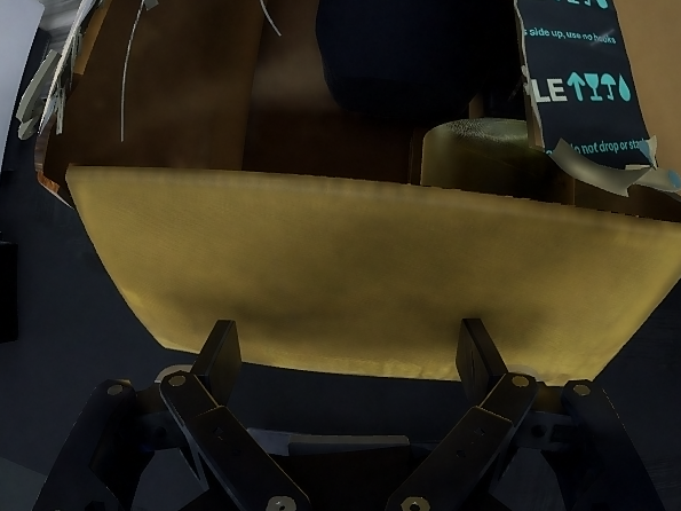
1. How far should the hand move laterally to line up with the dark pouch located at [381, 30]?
2.0 cm right or so.
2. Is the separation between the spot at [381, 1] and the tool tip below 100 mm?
No.
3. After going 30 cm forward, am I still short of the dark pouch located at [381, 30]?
No.
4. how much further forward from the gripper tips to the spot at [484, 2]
12.2 cm from the fingertips.
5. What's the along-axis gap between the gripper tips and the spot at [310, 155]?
19.8 cm.
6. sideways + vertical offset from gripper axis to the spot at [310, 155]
Go 3.2 cm left and 4.3 cm up.
